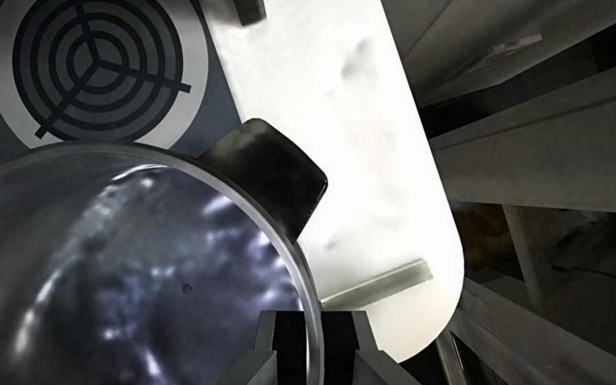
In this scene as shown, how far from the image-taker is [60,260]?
0.124 m

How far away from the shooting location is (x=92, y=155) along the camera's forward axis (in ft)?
0.249

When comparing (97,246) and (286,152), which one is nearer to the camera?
(286,152)

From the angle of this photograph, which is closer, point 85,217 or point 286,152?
point 286,152

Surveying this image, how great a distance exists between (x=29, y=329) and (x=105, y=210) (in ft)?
0.179

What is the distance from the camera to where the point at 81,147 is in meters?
0.073

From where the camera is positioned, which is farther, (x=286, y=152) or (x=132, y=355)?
(x=132, y=355)

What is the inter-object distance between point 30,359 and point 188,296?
0.061 m

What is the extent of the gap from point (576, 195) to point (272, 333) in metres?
0.419

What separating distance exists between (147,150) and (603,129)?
0.405 meters

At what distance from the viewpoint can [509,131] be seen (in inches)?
15.97

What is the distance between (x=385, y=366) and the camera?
0.226ft

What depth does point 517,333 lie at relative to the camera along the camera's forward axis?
53.4cm

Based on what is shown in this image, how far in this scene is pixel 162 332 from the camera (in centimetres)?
13.2

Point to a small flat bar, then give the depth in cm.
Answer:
[396, 278], 14.7 cm

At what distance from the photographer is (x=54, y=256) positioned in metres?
0.121

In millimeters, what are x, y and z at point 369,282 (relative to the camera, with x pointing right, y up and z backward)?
(32, -48, -147)

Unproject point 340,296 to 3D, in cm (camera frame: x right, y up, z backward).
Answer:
(1.7, -5.5, -14.6)
